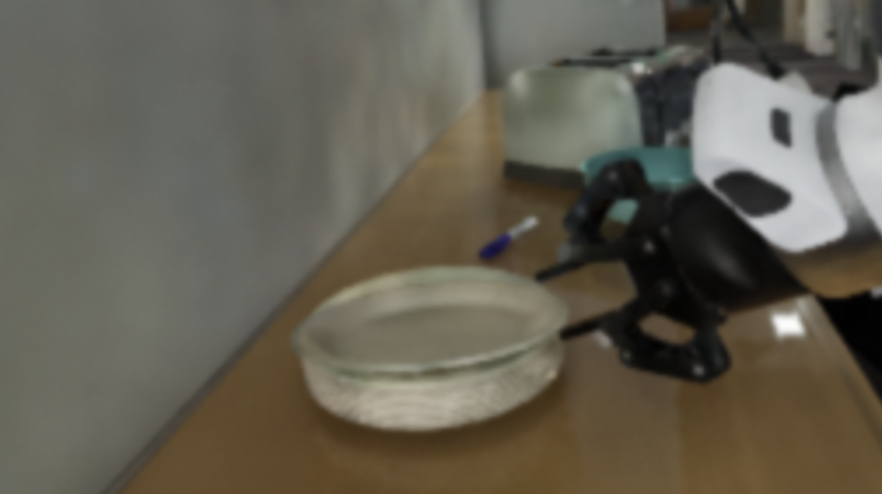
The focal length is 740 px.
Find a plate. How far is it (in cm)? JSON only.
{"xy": [369, 331], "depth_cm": 63.8}
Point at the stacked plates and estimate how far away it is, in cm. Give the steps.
Location: (344, 401)
Edge pixels: (315, 398), (556, 375)
Size in pixels = √((556 - 315)² + (398 - 375)²) = 242 px
Physical size ≈ 19.0 cm
Distance = focal length × physical size / size in pixels = 740 × 19.0 / 242 = 58.1 cm
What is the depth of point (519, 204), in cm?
107.5
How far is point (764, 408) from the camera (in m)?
0.540
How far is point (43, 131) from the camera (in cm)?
54.5
